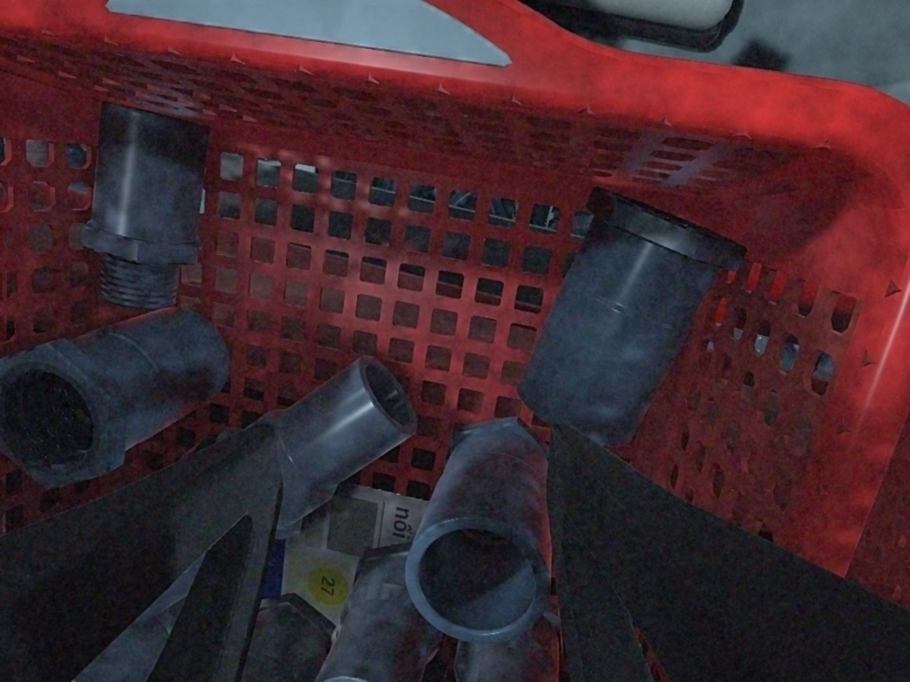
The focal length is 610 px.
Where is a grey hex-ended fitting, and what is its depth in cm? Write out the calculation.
Location: (78, 436)
Edge pixels: (93, 330), (128, 449)
Apparent span = √((128 − 93)² + (449 − 330)²) = 124 px
Physical span ≈ 3.4 cm
Depth = focal length × physical span / apparent span = 610 × 3.4 / 124 = 16.7 cm
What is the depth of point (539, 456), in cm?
18.0
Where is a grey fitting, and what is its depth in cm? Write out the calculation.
Location: (596, 389)
Edge pixels: (555, 297), (680, 347)
Apparent span = √((680 − 555)² + (347 − 297)²) = 135 px
Physical span ≈ 3.2 cm
Depth = focal length × physical span / apparent span = 610 × 3.2 / 135 = 14.5 cm
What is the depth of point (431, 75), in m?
0.097
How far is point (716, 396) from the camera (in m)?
0.148
